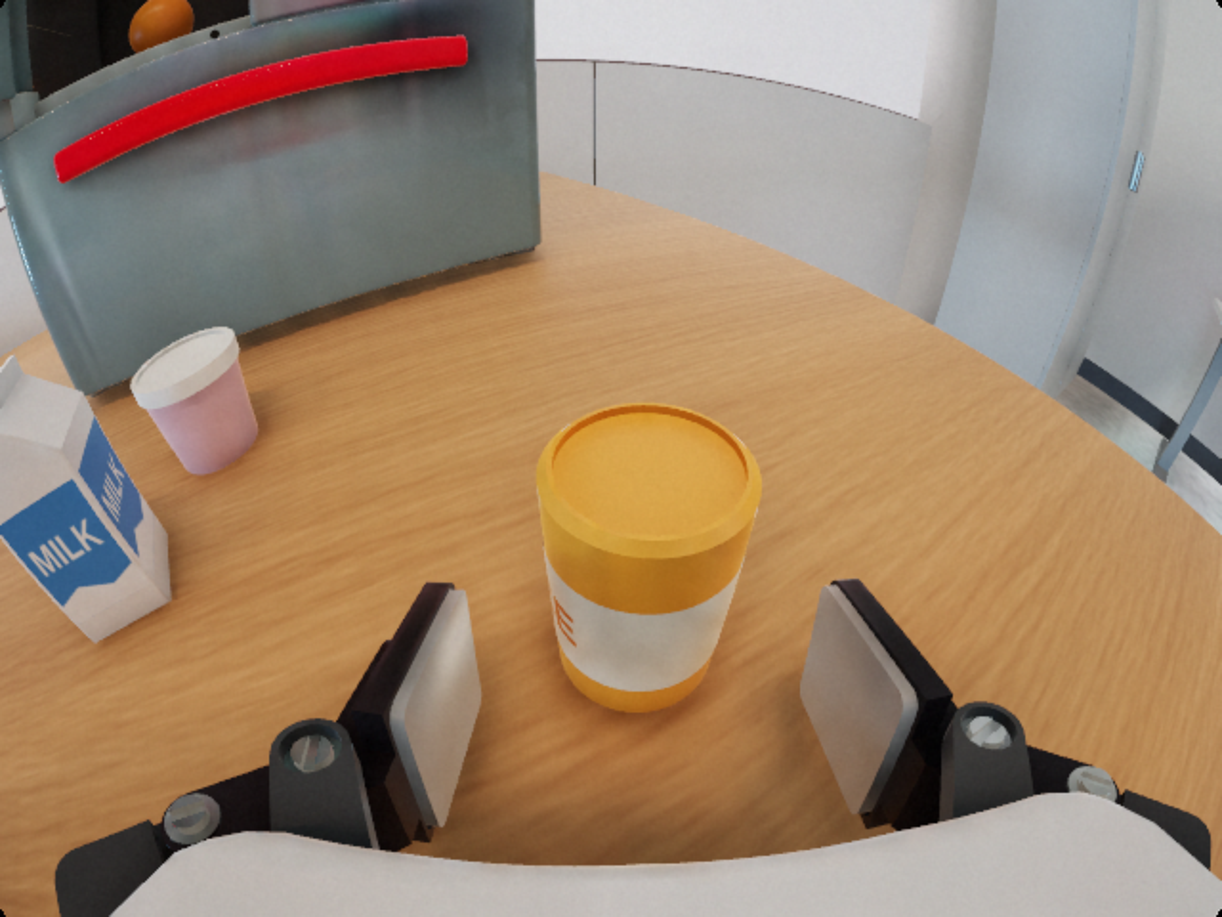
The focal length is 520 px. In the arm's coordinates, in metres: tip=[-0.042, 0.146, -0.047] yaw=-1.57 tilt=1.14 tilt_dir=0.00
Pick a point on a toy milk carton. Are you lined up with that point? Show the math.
Toy milk carton: at (102, 541)
Spot straight below the gripper: (636, 690)
Gap right in the image ≈ -0.172 m
Gap up in the image ≈ 0.008 m
Image right, in the arm's axes = (cos(yaw), sin(yaw)) = (cos(-1.57), sin(-1.57)) = (0.001, -1.000)
Image up, in the arm's axes = (-sin(yaw), cos(yaw)) = (1.000, 0.001)
Move = gap right × image right + gap up × image up = -0.172 × (0.001, -1.000) + 0.008 × (1.000, 0.001) = (0.008, 0.172) m
Goal = tip + move = (-0.042, 0.146) + (0.008, 0.172) = (-0.034, 0.318) m
Distance to move = √(0.008² + 0.172²) = 0.172 m
Lined up (within 0.02 m)? 0.172 ≥ 0.02, so no
